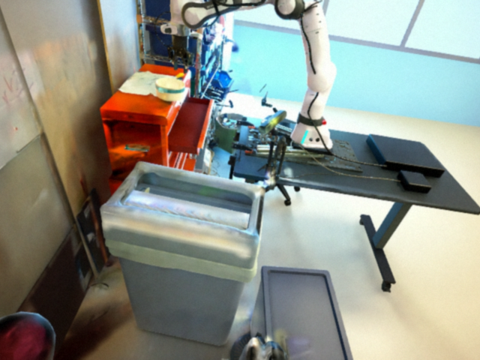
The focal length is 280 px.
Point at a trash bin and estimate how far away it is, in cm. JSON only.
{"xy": [210, 298], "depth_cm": 110.7}
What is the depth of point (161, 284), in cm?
109.3
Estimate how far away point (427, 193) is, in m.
1.387
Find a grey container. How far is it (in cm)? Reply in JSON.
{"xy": [138, 223], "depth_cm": 87.5}
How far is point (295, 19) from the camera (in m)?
1.146
